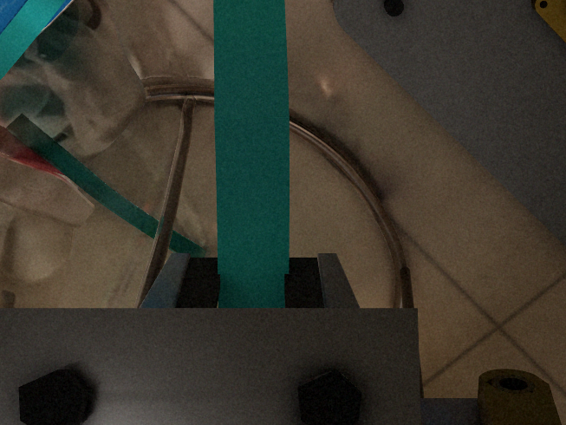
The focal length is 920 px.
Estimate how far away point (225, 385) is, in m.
0.06
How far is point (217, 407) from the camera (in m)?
0.05
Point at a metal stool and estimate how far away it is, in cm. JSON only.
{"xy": [149, 271], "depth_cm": 56.1}
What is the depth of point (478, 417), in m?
0.13
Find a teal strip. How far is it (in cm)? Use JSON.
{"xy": [250, 94], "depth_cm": 19.0}
